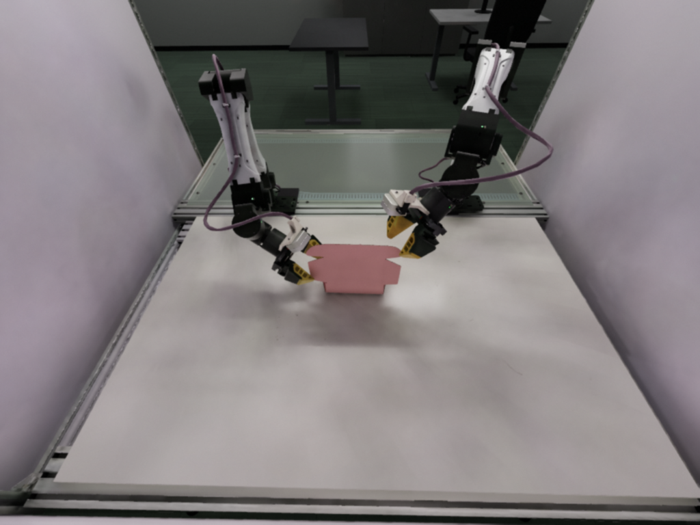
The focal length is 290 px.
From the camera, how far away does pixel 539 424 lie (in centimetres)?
55.4

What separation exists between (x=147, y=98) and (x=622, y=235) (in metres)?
1.32

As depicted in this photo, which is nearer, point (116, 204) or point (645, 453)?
point (645, 453)

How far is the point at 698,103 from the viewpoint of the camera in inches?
21.03

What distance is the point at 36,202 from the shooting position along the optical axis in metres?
0.56

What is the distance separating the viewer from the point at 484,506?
1.636 ft

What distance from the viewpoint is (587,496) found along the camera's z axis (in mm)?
498

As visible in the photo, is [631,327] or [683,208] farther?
[631,327]

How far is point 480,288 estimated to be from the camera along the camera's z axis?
2.497 ft

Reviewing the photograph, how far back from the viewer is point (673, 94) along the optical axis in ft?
1.89

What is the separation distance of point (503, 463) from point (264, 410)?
450mm

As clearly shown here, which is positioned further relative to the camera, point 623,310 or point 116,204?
point 116,204

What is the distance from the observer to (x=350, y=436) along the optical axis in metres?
0.54

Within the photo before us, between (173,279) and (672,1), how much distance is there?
4.187 feet

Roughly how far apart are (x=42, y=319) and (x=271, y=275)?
0.46m

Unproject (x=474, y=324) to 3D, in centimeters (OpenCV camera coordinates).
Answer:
(29.6, 14.8, 69.3)

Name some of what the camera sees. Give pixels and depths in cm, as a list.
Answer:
- pink cardboard box (351, 265): 66.9 cm

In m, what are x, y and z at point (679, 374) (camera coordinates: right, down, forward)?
(0.640, 0.219, 0.565)
